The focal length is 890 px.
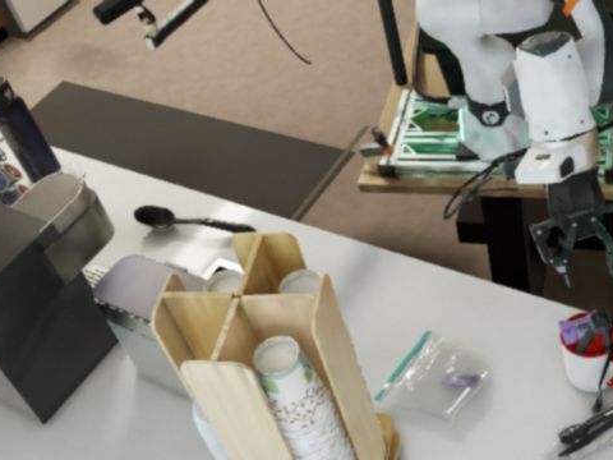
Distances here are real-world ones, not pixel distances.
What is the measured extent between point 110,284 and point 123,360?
0.23m

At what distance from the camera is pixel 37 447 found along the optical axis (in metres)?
1.63

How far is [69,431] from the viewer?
164.1 centimetres

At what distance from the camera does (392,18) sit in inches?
81.75

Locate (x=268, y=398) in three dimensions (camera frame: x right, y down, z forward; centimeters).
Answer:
(-4.7, 21.2, 112.2)

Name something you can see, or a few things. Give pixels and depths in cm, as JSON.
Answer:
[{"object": "clear zip bag", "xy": [448, 372], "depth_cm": 150.1}, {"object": "dark blue bottle", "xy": [14, 111], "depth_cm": 208.5}, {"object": "dark box", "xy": [36, 322], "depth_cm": 158.5}, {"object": "black utensil", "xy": [143, 214], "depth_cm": 200.0}]

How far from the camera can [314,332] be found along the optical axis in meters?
1.08

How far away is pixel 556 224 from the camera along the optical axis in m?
1.25

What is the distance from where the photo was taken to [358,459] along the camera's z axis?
1.31m

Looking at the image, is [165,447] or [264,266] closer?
[264,266]

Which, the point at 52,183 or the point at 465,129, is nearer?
the point at 52,183

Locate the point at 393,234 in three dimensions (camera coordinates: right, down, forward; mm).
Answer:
(298, 15, 3036)

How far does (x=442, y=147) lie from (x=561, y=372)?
0.67 meters

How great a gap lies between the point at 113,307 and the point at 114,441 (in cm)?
25.5

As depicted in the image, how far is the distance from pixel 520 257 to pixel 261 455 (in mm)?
1098

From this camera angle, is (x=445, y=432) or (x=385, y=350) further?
(x=385, y=350)

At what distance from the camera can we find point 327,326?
1.12m

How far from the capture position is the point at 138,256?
5.275 ft
